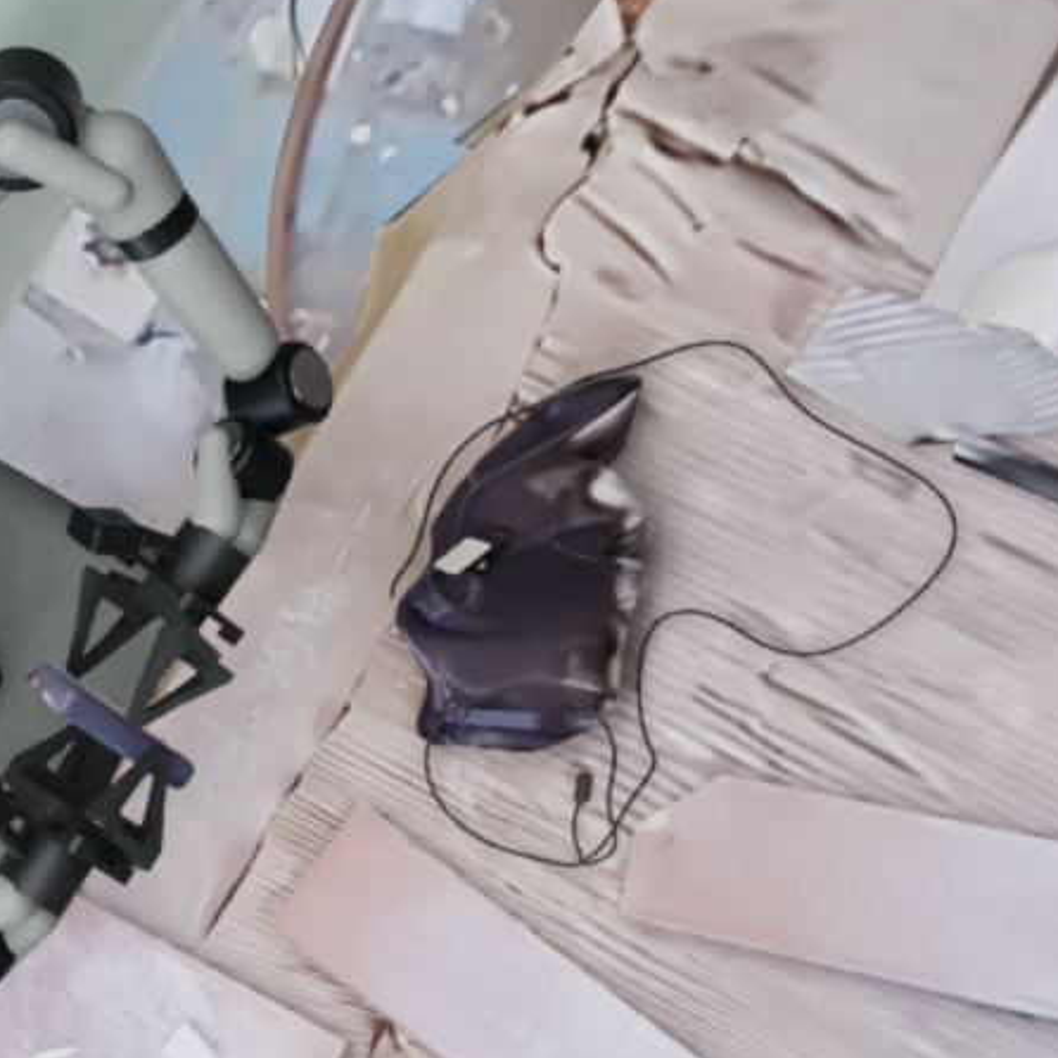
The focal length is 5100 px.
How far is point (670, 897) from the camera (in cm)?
368.9
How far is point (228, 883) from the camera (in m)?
3.871
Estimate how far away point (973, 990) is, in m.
3.573
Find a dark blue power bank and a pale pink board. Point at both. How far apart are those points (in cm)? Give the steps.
Dark blue power bank: at (69, 703), depth ~ 363.6 cm
Pale pink board: at (1047, 902), depth ~ 357.1 cm
Difference across the image ~ 69.6 cm
Depth difference = 363.6 - 357.1 = 6.5 cm
Total distance = sqrt(difference across the image**2 + depth difference**2) = sqrt(69.6**2 + 6.5**2) = 69.9 cm
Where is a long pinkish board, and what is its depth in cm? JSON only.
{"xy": [383, 876], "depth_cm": 380.1}
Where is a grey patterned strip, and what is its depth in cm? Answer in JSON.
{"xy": [862, 373], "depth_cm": 376.6}
